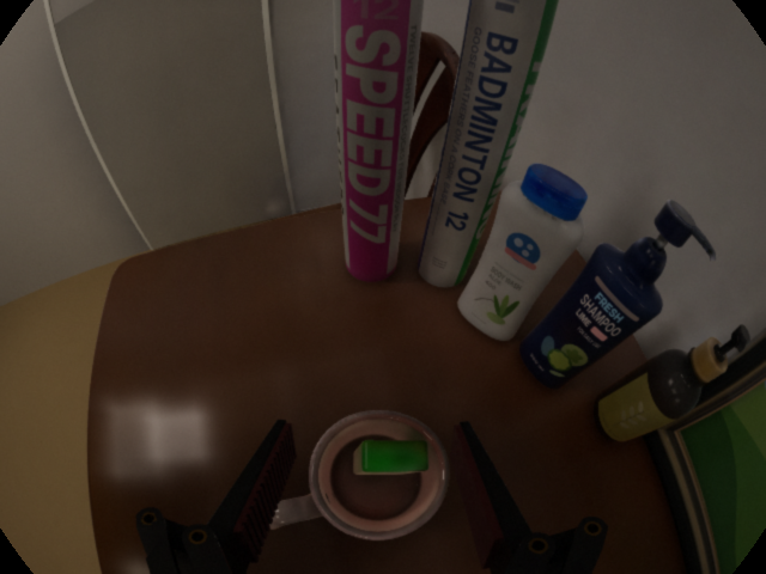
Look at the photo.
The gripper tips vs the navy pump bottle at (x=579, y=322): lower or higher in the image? lower
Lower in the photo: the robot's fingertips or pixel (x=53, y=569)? pixel (x=53, y=569)
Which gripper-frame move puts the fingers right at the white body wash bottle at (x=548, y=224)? right by 13.8 centimeters / up by 11.2 centimeters / forward by 9.2 centimeters
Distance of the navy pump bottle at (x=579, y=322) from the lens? approx. 24.2 centimeters
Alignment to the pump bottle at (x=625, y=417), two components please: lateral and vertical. right by 26.2 centimeters / down by 7.7 centimeters
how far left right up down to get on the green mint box right by 1.5 centimeters / down by 4.5 centimeters
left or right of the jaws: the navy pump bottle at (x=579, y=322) right
